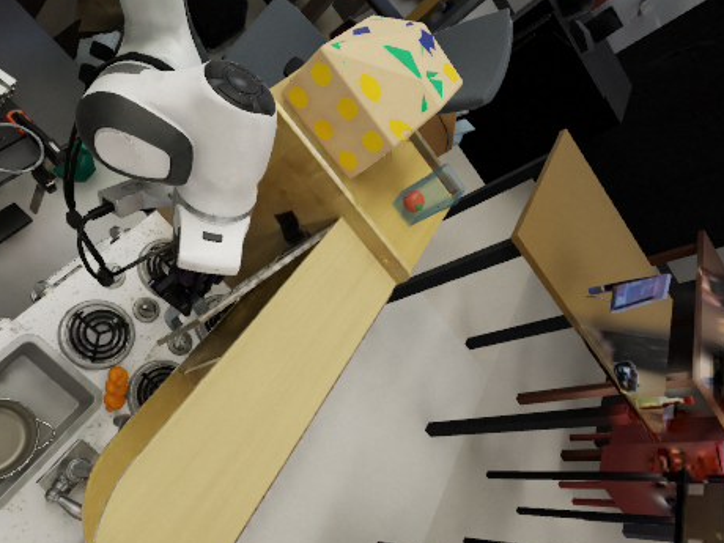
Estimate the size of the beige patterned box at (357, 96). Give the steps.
True size: about 24.0 cm
Opposite edges: (312, 133), (433, 37)
Size in pixels = sqrt((433 - 312)^2 + (133 - 37)^2) = 154 px
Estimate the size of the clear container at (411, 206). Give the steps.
True size: about 12.1 cm
Opposite edges: (399, 216), (459, 178)
Size in pixels = sqrt((459 - 399)^2 + (216 - 178)^2) = 71 px
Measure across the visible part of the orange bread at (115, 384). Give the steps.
True size: about 8.2 cm
Opposite edges: (113, 412), (118, 366)
Size in pixels = sqrt((118 - 113)^2 + (412 - 366)^2) = 46 px
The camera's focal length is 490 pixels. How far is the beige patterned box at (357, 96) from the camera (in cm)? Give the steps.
Distance from the camera = focal length * true size / size in pixels = 490 * 24.0 / 154 = 76.4 cm
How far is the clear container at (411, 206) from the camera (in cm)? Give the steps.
Distance from the camera = focal length * true size / size in pixels = 490 * 12.1 / 71 = 83.5 cm
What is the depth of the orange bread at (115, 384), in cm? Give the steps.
Distance from the camera = focal length * true size / size in pixels = 490 * 8.2 / 46 = 87.3 cm
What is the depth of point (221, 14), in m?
2.003
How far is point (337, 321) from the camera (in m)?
0.764
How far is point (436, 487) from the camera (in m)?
2.164
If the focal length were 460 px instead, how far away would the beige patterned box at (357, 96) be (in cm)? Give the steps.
Distance from the camera = focal length * true size / size in pixels = 460 * 24.0 / 154 = 71.7 cm
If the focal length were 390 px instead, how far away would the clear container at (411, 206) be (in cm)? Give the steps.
Distance from the camera = focal length * true size / size in pixels = 390 * 12.1 / 71 = 66.5 cm
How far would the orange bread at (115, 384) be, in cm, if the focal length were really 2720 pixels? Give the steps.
Distance from the camera = focal length * true size / size in pixels = 2720 * 8.2 / 46 = 484.9 cm
